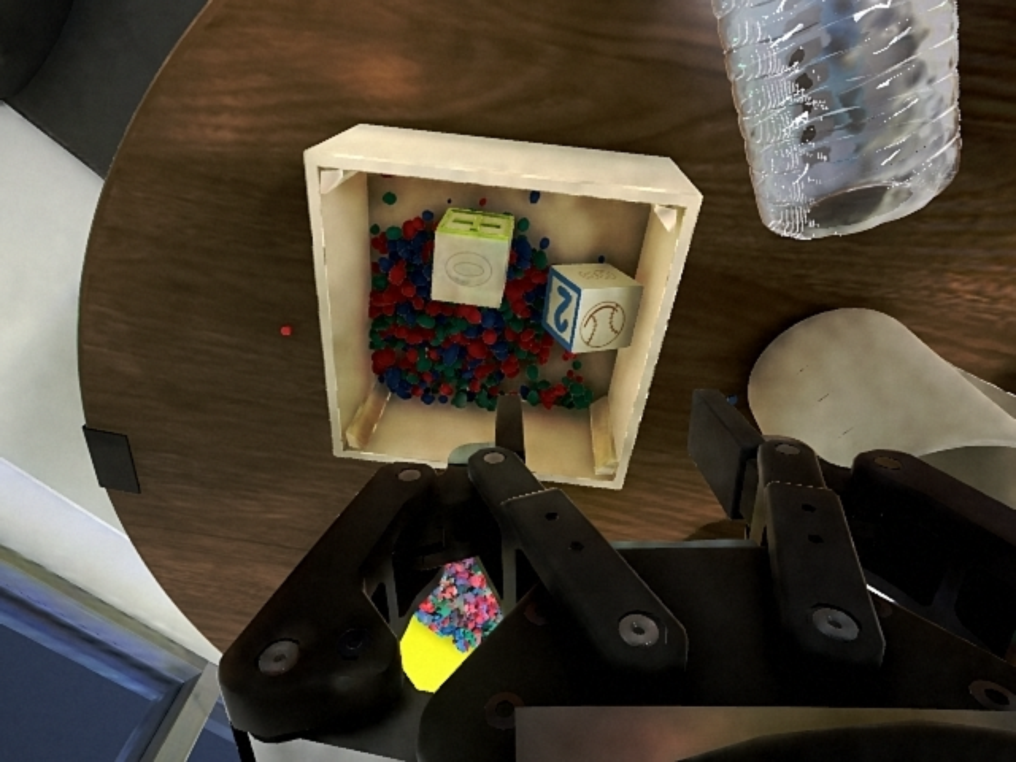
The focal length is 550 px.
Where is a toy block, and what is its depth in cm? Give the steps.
Location: (469, 281)
Edges: (464, 303), (477, 211)
Apparent size = √((477 − 464)² + (303 − 211)²) = 93 px
Physical size ≈ 3.9 cm
Distance from the camera = focal length × physical size ÷ apparent size = 550 × 3.9 ÷ 93 = 23.1 cm
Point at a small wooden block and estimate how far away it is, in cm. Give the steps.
Location: (589, 291)
Edges: (544, 302), (637, 314)
Apparent size = √((637 − 544)² + (314 − 302)²) = 94 px
Physical size ≈ 4.1 cm
Distance from the camera = focal length × physical size ÷ apparent size = 550 × 4.1 ÷ 94 = 24.0 cm
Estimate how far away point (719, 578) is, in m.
0.090
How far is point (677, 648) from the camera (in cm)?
7.0
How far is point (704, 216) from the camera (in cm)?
24.4
